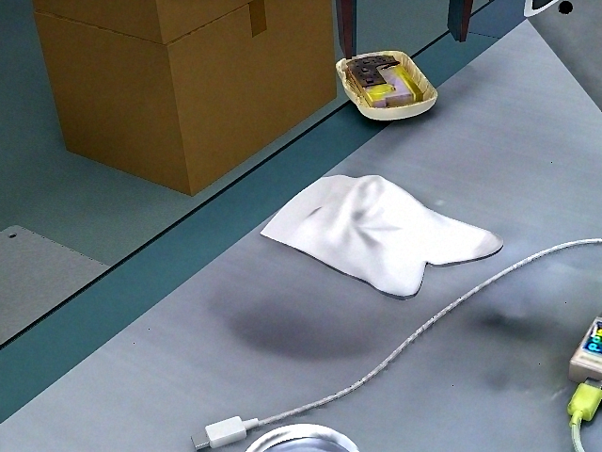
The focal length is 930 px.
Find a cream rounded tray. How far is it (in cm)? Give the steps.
Position in the image: (372, 92)
Edges: (347, 95), (423, 75)
Span in the image = √((423 - 347)² + (95 - 75)²) = 79 px
Physical span ≈ 6.0 cm
Depth = focal length · physical span / span in the image = 930 · 6.0 / 79 = 70.6 cm
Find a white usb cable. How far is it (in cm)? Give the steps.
Position in the image: (583, 403)
Edges: (567, 409), (592, 417)
Span in the image = √((592 - 567)² + (417 - 409)²) = 26 px
Physical span ≈ 1.1 cm
Depth = focal length · physical span / span in the image = 930 · 1.1 / 26 = 39.3 cm
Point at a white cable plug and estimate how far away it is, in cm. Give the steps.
Position in the image: (221, 438)
Edges: (193, 443), (258, 421)
Span in the image = √((258 - 193)² + (443 - 421)²) = 69 px
Physical span ≈ 3.2 cm
Depth = focal length · physical span / span in the image = 930 · 3.2 / 69 = 43.1 cm
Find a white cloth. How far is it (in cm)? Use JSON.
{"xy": [373, 234], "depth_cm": 55.5}
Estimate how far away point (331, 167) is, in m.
0.635
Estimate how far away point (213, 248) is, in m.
0.566
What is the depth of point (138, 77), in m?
1.966
